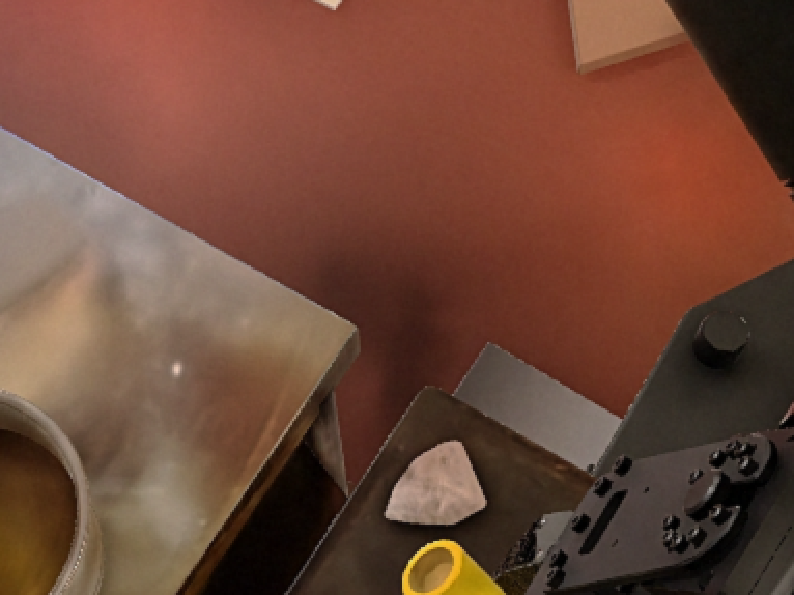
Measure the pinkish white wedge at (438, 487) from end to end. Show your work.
True size ≈ 5.8 cm
Edges: (385, 514), (473, 470)
Size in the image = √((473 − 385)² + (514 − 470)²) = 98 px
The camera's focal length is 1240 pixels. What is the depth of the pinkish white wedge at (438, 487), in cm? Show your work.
Depth = focal length × true size ÷ size in the image = 1240 × 5.8 ÷ 98 = 73.4 cm
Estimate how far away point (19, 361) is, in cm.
78.7
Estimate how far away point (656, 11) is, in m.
1.935
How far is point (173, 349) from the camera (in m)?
0.788
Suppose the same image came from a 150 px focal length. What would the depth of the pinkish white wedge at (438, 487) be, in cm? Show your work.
Depth = focal length × true size ÷ size in the image = 150 × 5.8 ÷ 98 = 8.9 cm
